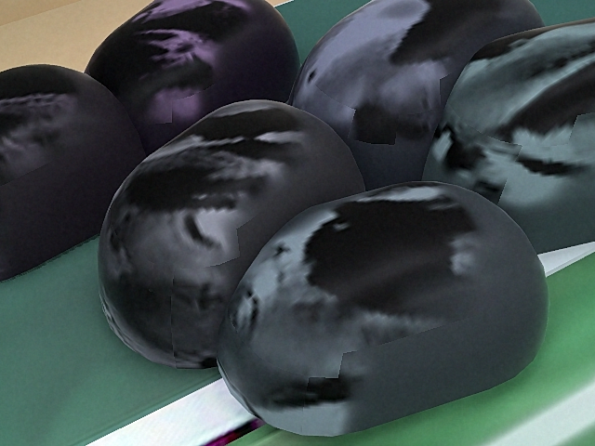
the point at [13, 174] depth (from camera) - 590 millimeters
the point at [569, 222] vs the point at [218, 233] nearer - The point at [218, 233]
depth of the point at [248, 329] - 508 millimeters
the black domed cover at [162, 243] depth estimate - 520 millimeters
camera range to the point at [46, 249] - 627 millimeters
